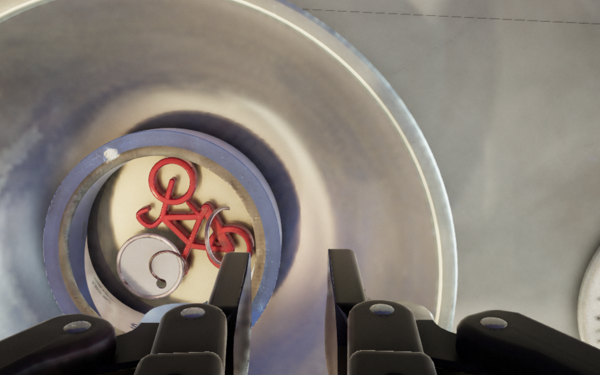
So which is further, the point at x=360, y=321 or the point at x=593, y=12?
the point at x=593, y=12

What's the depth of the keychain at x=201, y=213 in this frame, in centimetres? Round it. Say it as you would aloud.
twenty-six centimetres

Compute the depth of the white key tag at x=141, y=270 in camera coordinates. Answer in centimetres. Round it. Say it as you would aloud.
twenty-seven centimetres

